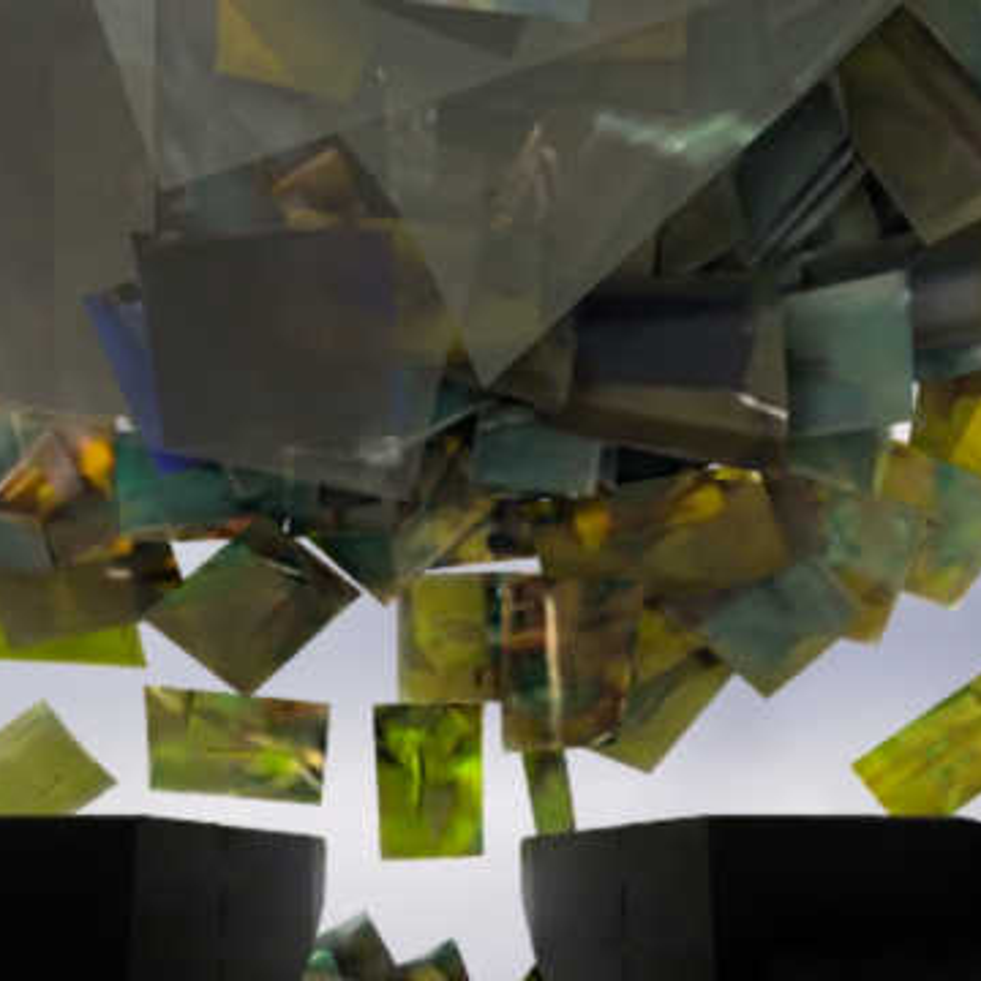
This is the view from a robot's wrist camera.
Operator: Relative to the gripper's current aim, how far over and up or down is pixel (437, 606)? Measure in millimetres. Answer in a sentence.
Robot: In the plane at right angles to the fingers, the tool must move to align with pixel (437, 606) by 3 mm to the right and 45 mm up.
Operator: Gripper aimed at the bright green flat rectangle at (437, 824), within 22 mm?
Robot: Yep
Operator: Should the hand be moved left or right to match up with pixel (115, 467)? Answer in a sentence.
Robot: In the photo, pixel (115, 467) is found to the left of the gripper.
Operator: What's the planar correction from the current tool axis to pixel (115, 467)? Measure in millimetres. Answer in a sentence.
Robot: Aligning the claw with pixel (115, 467) in gripper coordinates takes 65 mm to the left and 74 mm up.
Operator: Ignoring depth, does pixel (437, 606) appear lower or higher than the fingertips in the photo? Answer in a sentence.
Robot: In the photo, pixel (437, 606) appears higher than the fingertips.
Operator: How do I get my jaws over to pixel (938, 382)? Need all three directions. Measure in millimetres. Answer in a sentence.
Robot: For the tool tip to get to pixel (938, 382), move it 106 mm to the right, 91 mm up and 7 mm forward.
